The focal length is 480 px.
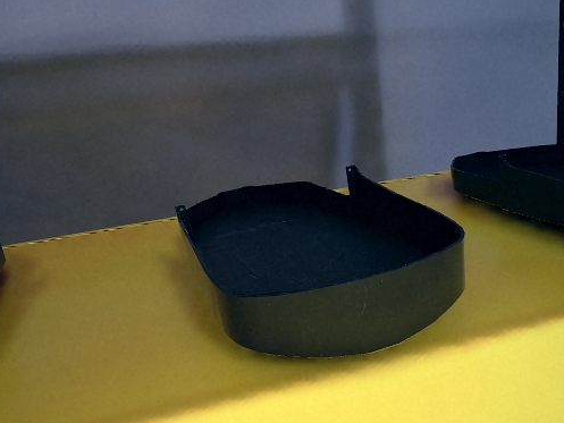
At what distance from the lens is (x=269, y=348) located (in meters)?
0.23

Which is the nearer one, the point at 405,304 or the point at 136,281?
the point at 405,304

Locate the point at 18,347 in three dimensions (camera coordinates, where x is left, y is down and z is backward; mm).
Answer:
(157, 81, -282)

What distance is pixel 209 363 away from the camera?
0.24m

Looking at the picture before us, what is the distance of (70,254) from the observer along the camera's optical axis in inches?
18.11

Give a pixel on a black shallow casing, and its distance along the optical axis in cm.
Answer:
(529, 183), 37.5 cm

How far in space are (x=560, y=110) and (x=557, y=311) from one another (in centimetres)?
50.7

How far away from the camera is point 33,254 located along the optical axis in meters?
0.47

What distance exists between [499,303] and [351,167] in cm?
15.5

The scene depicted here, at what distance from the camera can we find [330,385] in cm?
21.6

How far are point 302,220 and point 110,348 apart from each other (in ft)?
0.72

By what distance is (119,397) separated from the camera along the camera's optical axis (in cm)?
22.3

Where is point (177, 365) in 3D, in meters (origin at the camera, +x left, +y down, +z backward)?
(0.053, 0.079, -0.244)

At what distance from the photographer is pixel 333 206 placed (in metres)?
0.42

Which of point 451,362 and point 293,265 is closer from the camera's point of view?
point 451,362

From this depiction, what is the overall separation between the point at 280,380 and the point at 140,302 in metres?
0.14

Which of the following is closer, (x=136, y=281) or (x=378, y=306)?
(x=378, y=306)

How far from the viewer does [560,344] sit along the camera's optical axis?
0.750 feet
